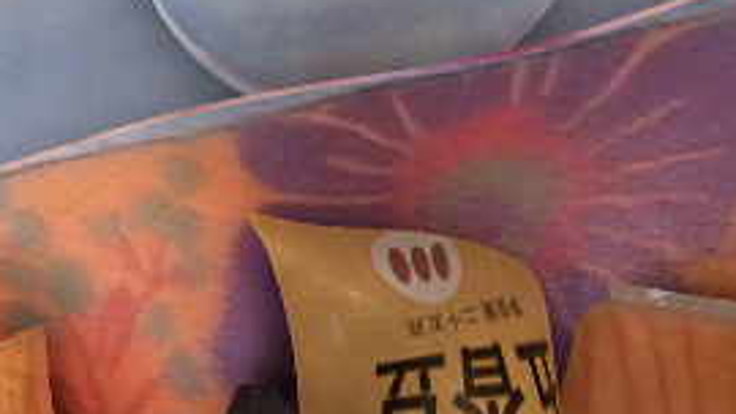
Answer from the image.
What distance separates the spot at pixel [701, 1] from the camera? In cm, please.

I'd estimate 13.0 centimetres.

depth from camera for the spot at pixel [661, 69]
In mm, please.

Roughly 133 millimetres.

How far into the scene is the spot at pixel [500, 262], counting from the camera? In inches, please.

Around 5.3 inches.

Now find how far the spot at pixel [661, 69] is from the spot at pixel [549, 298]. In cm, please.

Best guess: 4.8 centimetres.

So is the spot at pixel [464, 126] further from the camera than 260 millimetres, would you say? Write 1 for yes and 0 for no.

0

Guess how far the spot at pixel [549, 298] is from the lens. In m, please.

Depth: 0.140 metres.

